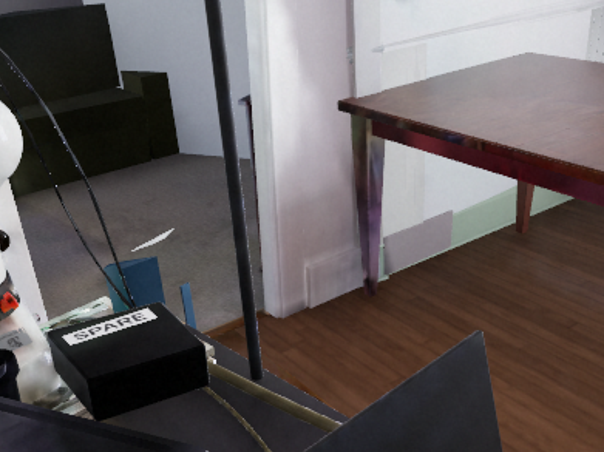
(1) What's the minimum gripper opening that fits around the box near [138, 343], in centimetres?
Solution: 15.4
